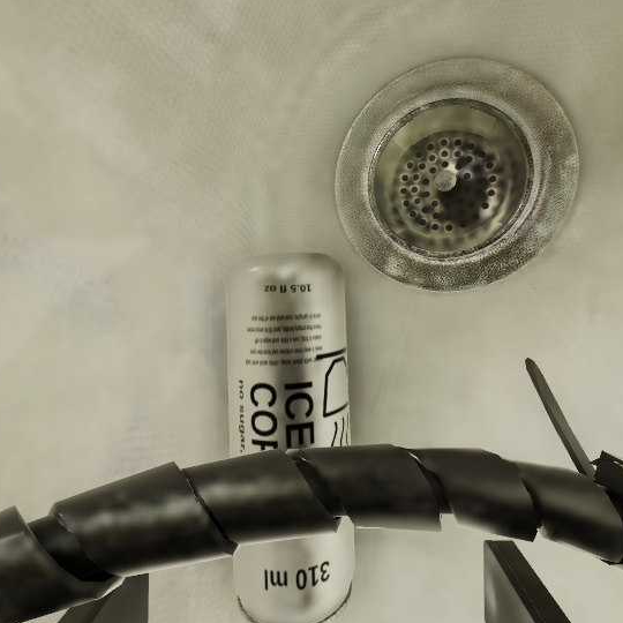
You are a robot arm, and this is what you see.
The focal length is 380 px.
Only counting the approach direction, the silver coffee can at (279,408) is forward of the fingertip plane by 44 mm.
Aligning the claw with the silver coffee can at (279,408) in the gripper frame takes 19 mm left and 26 mm up.
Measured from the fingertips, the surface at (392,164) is 178 mm away.
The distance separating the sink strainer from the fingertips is 172 mm.
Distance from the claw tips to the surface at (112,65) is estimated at 173 mm.
